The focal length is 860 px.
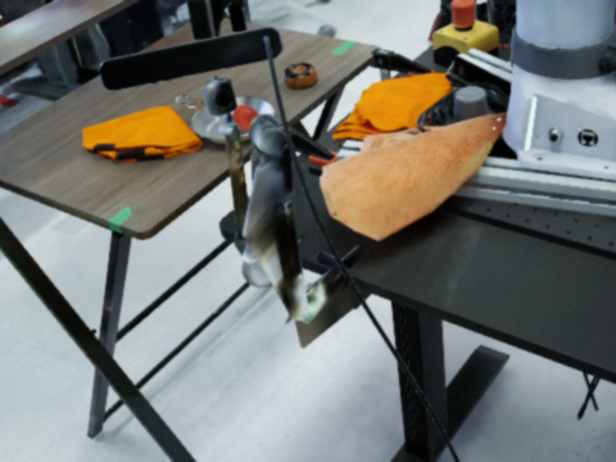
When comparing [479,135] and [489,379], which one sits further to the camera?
[489,379]

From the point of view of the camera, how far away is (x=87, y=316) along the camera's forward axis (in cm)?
217.6

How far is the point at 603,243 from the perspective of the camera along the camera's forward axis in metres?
0.969

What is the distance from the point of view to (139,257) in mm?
2361

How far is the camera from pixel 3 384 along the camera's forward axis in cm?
200.7

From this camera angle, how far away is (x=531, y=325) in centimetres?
89.7

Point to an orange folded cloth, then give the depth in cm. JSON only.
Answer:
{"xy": [123, 145], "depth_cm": 136.2}

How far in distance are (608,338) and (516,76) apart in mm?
343

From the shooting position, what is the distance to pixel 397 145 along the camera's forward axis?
1081 millimetres

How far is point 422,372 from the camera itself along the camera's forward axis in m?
1.481

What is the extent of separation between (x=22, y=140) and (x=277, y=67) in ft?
1.516

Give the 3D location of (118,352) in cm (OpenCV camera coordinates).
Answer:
(-44.7, 28.7, 205.0)

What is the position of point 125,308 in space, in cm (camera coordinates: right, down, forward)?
(-46.0, 19.5, 218.4)

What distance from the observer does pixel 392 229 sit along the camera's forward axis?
990 mm

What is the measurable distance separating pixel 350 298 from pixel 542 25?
1.266ft

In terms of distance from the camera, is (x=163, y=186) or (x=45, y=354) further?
(x=45, y=354)

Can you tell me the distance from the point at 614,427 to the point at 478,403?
271 mm

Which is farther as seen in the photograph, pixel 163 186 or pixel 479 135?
pixel 163 186

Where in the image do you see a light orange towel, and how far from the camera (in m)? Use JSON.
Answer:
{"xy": [381, 179], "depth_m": 1.024}
